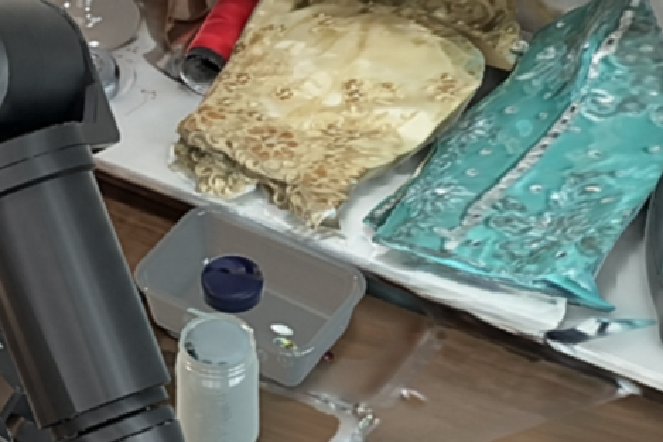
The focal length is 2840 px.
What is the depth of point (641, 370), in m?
2.290
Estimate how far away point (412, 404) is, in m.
2.322
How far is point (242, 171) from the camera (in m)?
2.375
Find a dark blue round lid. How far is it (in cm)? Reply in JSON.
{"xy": [241, 287], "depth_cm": 236.4}
